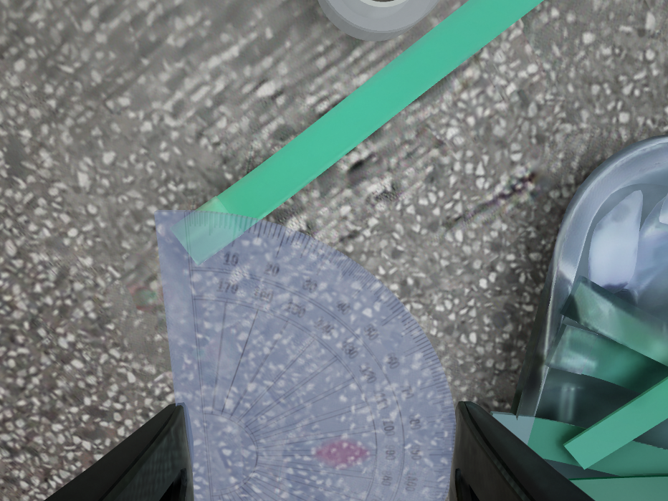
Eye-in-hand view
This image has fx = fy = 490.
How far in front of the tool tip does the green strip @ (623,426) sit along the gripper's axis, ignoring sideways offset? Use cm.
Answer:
~6.5 cm
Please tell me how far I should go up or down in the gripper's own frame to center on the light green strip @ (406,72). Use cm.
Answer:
5.9 cm up
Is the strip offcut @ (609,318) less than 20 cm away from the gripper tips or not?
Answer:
Yes
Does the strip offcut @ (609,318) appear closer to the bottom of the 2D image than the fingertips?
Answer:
No
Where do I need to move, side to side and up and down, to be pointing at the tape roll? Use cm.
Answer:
0.8 cm to the right, 7.5 cm up
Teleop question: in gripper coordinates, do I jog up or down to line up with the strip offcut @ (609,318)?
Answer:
Down
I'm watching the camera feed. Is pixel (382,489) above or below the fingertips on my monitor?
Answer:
Below
